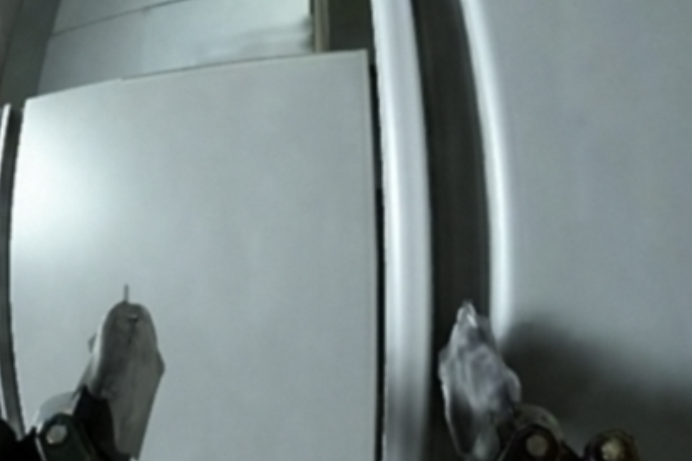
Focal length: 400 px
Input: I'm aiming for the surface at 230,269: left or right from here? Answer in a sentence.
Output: Aligning the TCP with the surface at 230,269 requires a shift to the left.
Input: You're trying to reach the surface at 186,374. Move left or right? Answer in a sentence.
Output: In this image, the surface at 186,374 sits on the gripper's left.
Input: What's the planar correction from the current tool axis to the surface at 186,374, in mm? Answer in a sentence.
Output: In the gripper's own frame, pointing the fingers straight at the surface at 186,374 calls for a shift of 70 millimetres left and 107 millimetres down.
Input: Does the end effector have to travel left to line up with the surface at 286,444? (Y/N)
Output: Y
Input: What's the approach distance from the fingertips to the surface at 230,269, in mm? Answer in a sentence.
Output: In the gripper's forward direction, the gap from the tips to the surface at 230,269 measures 76 millimetres.
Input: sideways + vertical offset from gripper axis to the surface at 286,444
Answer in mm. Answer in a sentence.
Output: To line the gripper up with the surface at 286,444 in its own frame, it should move 12 millimetres left and 131 millimetres down.
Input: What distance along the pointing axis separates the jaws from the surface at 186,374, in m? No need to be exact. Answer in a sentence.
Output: Counting only the direction the gripper points, the surface at 186,374 is ahead of the jaw tips by 0.04 metres.
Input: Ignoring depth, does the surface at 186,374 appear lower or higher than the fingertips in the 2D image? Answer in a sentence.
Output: The surface at 186,374 is lower in the 2D image.
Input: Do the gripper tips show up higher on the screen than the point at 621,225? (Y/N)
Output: N.
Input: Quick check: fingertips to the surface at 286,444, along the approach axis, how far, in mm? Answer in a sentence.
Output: Along where the gripper points, the separation between its tips and the surface at 286,444 is 8 millimetres.
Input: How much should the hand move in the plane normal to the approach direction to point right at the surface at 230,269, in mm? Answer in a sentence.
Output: The alignment correction needed for the surface at 230,269 in gripper coordinates is 42 millimetres left and 56 millimetres down.
